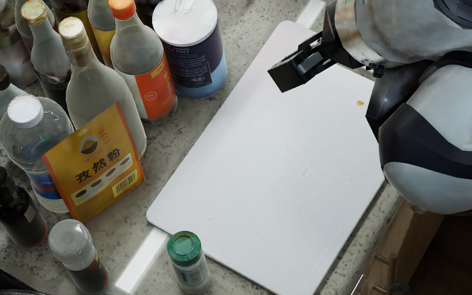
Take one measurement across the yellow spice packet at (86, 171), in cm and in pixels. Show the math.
True size: about 11.7 cm
Edges: (58, 191), (133, 140)
Apparent size = sqrt((133 - 58)^2 + (191 - 140)^2) = 91 px
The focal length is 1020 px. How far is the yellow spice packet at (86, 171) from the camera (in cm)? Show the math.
Distance from the camera = focal length * true size / apparent size = 1020 * 11.7 / 91 = 131.1 cm
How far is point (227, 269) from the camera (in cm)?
131.0
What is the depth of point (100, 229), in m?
1.352
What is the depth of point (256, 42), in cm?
147.3
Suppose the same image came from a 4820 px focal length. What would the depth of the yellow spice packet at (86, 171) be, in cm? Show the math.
Distance from the camera = focal length * true size / apparent size = 4820 * 11.7 / 91 = 619.7 cm
